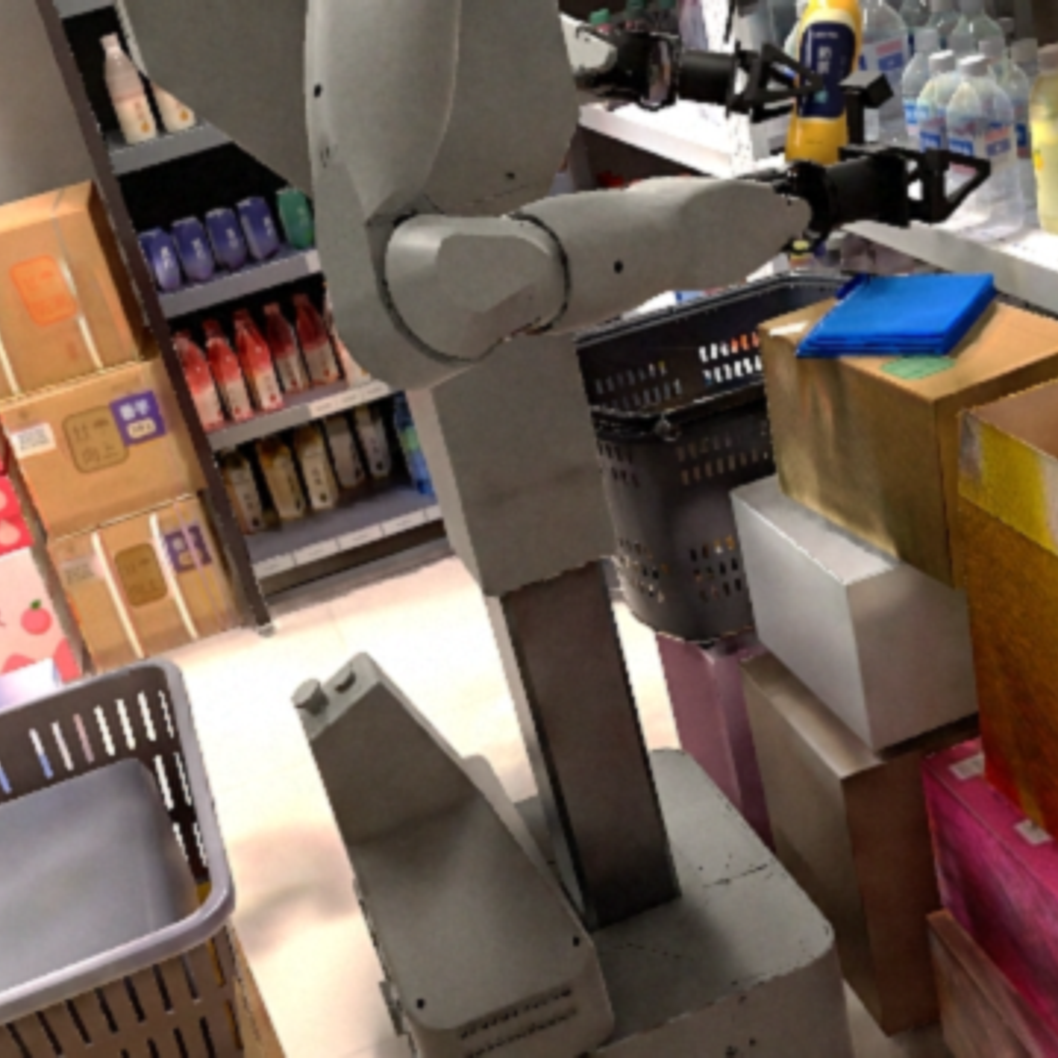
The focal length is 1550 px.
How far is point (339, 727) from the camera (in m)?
1.701
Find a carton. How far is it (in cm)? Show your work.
Pixel: (27, 277)
Edge pixels: (9, 203), (62, 382)
Apparent span = sqrt((62 - 9)^2 + (382 - 203)^2) = 187 px
Physical span: about 40.1 cm
Depth = focal length * physical span / apparent span = 1550 * 40.1 / 187 = 332.4 cm
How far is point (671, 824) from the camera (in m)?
2.029
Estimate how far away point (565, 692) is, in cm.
174.8
